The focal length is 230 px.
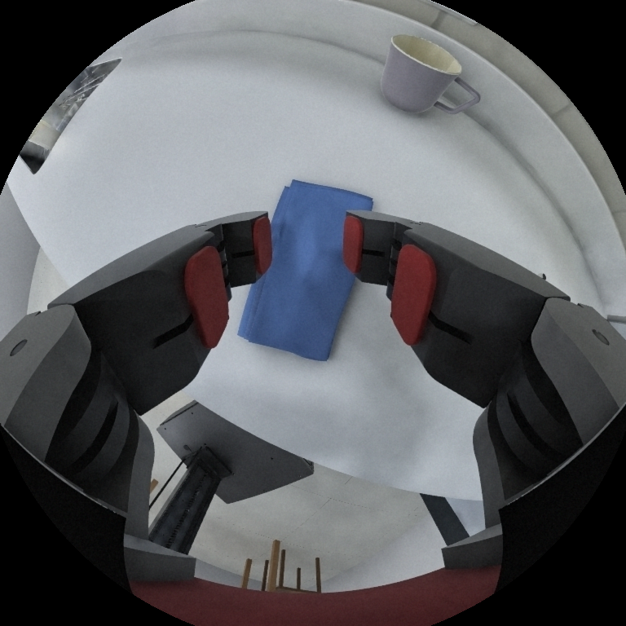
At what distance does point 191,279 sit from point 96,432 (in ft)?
0.158

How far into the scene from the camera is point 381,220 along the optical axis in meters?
0.112

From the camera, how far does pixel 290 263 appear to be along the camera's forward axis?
0.219 m

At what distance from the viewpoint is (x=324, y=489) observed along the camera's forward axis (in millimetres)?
1237

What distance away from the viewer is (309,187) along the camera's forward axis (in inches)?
8.55

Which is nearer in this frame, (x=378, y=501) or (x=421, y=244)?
(x=421, y=244)

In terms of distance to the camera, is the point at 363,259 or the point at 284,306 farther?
the point at 284,306

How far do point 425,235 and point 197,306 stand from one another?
0.270 ft

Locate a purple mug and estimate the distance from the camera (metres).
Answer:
(409, 89), 0.166 metres

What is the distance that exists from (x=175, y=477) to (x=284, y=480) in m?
1.149

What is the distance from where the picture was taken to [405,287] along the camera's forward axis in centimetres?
8.0

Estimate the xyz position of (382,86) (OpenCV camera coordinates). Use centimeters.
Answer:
(9.3, -30.3, 19.1)

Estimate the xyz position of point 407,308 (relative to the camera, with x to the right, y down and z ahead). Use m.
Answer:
(0.034, -0.002, 0.078)

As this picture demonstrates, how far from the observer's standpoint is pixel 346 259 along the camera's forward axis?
0.149 m

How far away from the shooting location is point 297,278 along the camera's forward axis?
220 millimetres

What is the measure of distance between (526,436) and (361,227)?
0.120 metres

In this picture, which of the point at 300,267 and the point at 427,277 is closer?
the point at 427,277

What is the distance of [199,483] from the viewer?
2.081ft
